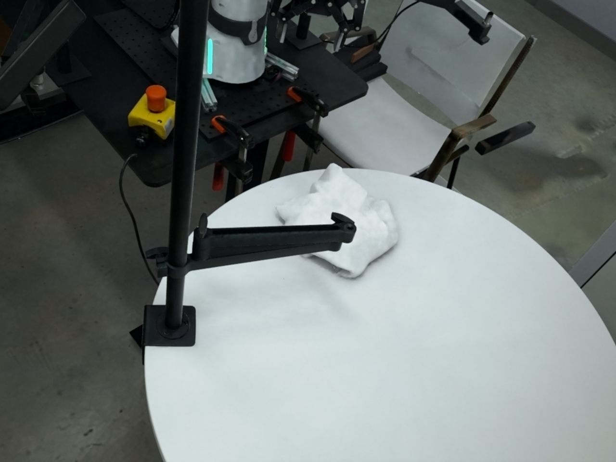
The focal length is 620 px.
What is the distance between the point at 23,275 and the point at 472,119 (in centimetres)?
145.3

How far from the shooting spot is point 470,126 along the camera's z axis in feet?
5.859

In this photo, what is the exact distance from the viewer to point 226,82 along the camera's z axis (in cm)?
134.1

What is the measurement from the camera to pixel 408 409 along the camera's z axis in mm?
1048

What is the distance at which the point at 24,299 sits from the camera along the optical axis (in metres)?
1.796

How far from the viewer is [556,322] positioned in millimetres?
1231

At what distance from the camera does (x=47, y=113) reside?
2.205 meters

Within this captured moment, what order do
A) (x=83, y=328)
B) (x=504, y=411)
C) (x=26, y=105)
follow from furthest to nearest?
1. (x=83, y=328)
2. (x=504, y=411)
3. (x=26, y=105)

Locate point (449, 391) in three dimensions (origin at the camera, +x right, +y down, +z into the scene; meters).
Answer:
(0.247, 0.280, 1.085)

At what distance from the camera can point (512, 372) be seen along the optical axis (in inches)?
44.74

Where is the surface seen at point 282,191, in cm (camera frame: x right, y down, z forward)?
(-5.4, -8.2, 130.1)

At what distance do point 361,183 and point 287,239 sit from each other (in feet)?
1.573

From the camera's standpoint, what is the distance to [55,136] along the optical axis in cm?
220.9

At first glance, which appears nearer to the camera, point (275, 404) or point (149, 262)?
point (275, 404)

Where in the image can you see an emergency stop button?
(155,113)

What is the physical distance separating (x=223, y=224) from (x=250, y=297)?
0.174m

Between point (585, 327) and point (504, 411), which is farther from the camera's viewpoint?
point (585, 327)

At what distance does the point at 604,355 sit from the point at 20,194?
1755mm
